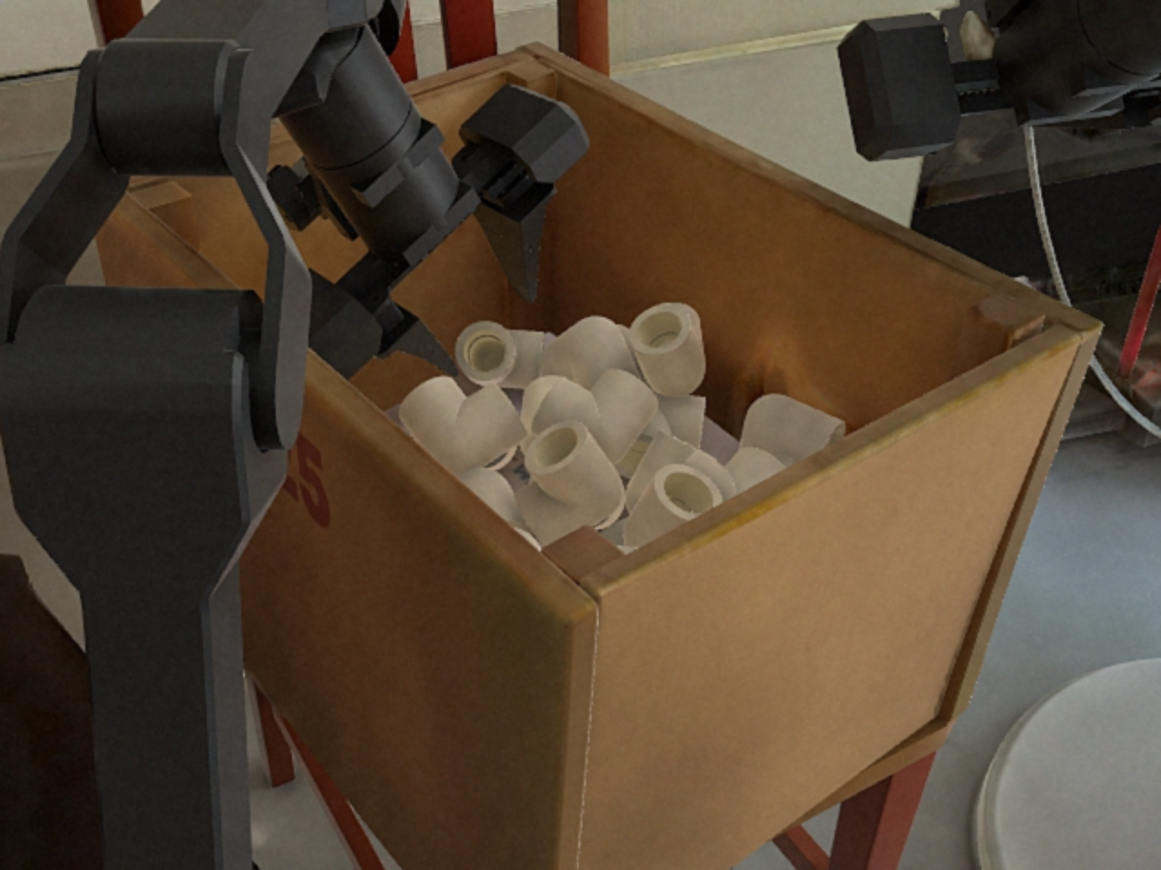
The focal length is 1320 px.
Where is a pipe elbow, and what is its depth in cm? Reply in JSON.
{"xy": [588, 497], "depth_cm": 60.4}
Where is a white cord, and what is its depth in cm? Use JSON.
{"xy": [1060, 287], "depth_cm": 117.7}
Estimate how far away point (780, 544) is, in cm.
50.5
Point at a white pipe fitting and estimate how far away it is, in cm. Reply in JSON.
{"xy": [485, 419], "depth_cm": 63.6}
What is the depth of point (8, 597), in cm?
84.1
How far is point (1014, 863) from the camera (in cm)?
108.6
